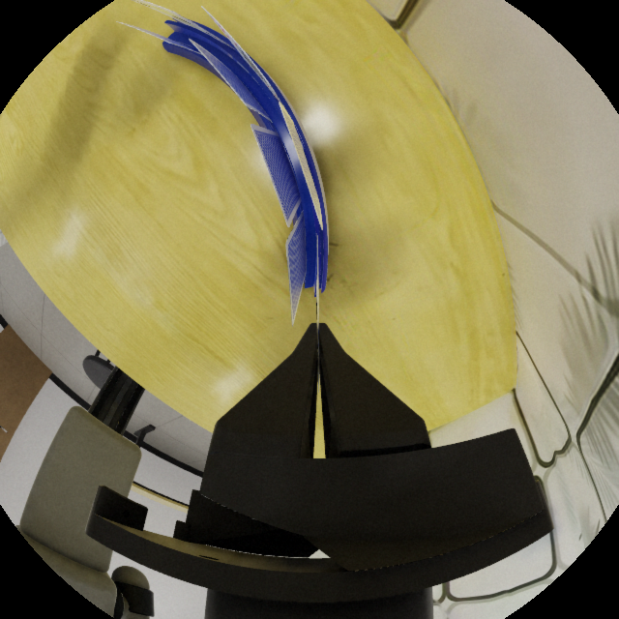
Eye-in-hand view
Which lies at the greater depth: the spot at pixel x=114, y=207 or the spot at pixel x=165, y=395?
The spot at pixel x=165, y=395 is more distant.
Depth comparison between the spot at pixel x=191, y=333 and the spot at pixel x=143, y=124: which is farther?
I think the spot at pixel x=191, y=333.
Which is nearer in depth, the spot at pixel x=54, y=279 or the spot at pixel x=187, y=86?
The spot at pixel x=187, y=86, I think.
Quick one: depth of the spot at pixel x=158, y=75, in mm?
I'd say 129 mm.
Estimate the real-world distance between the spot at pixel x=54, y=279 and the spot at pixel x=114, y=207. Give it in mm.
About 215 mm.
